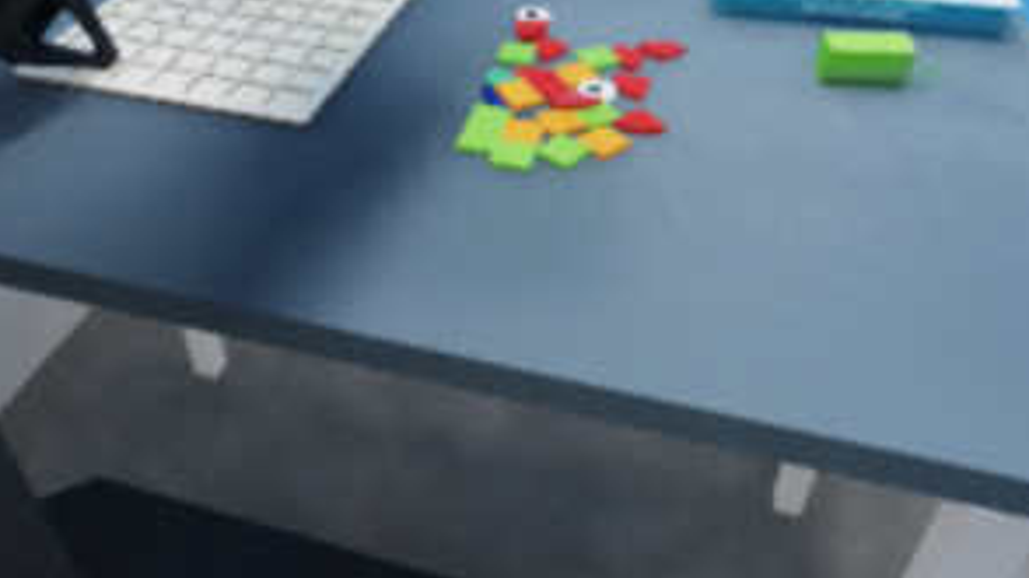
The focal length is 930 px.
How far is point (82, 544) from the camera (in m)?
0.91
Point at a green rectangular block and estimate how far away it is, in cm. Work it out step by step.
Pixel: (859, 54)
Endpoints: (815, 61), (912, 61)
Size in the image = 912 - 815 = 97 px
True size ≈ 6.5 cm
Depth = focal length * true size / size in the image = 930 * 6.5 / 97 = 62.3 cm
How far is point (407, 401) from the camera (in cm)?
136.3
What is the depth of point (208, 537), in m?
0.91
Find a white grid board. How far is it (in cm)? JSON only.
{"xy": [288, 75], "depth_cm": 63.7}
